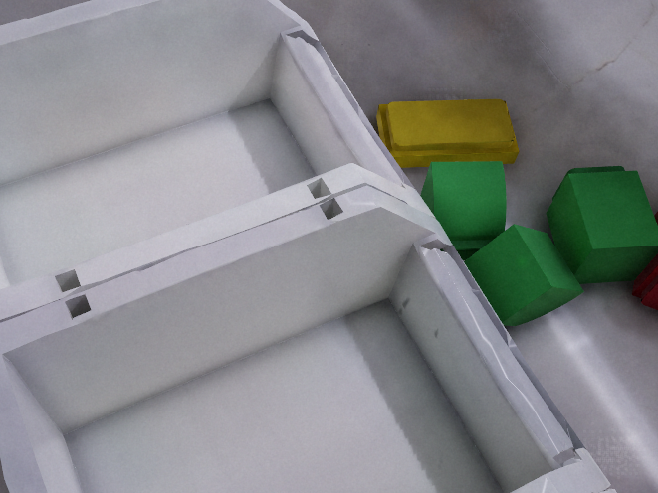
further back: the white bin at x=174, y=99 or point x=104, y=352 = the white bin at x=174, y=99
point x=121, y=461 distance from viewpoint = 30.1 cm
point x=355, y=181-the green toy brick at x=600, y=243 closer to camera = point x=355, y=181
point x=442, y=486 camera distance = 30.6 cm
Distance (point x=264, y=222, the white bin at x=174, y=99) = 12.4 cm
